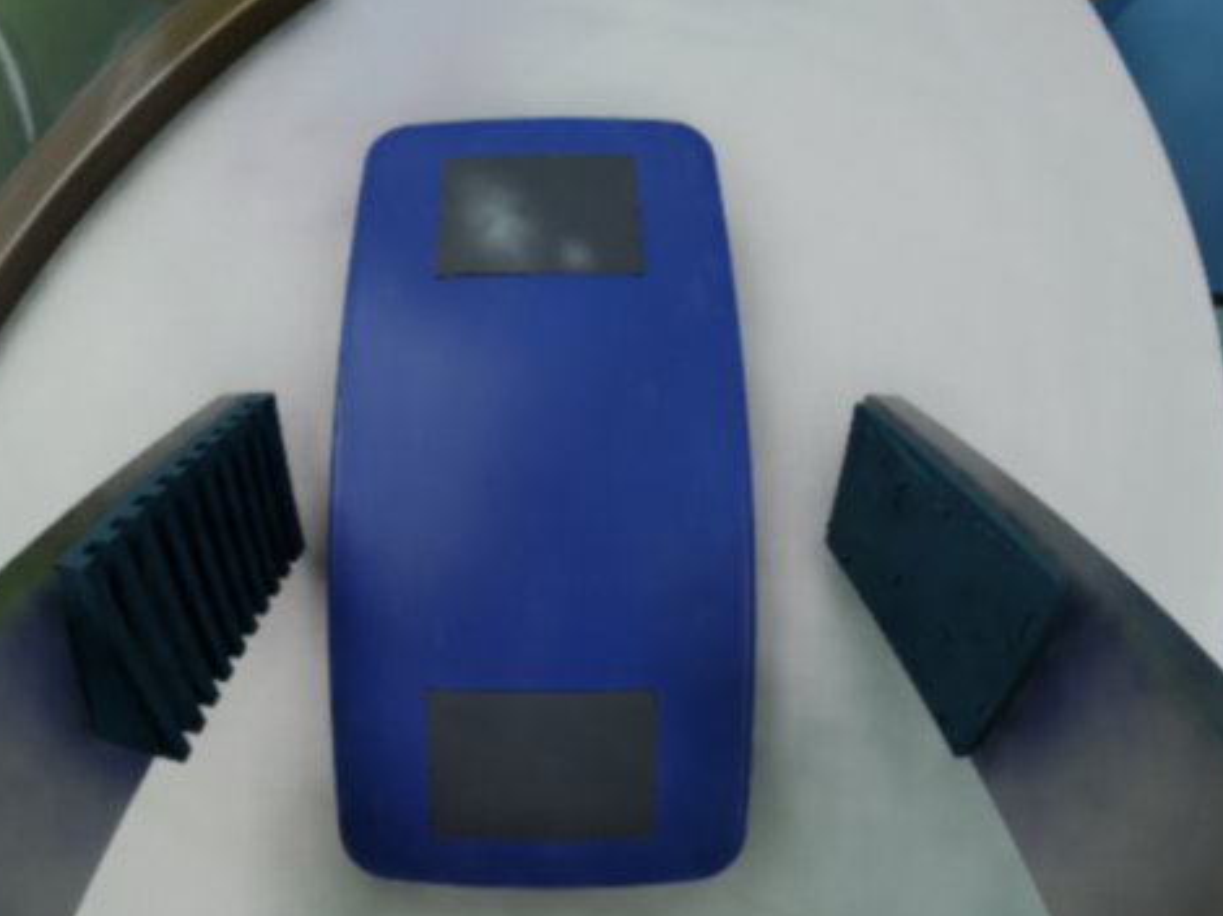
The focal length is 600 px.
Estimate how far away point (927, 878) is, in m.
0.08
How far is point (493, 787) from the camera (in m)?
0.07
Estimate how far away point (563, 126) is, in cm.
8.1
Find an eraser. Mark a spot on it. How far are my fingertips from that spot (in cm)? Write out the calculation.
Where the fingertips would meet: pixel (562, 476), depth ~ 7.7 cm
Eraser: pixel (474, 737), depth ~ 6.6 cm
Forward = object depth - fingertip depth = 6.6 - 7.7 = -1.1 cm
Right of the fingertips ~ -1.1 cm
Down from the fingertips ~ 3.1 cm
Distance = sqrt(forward**2 + right**2 + down**2) = sqrt((-1.1)**2 + (-1.1)**2 + 3.1**2) = 3.5 cm
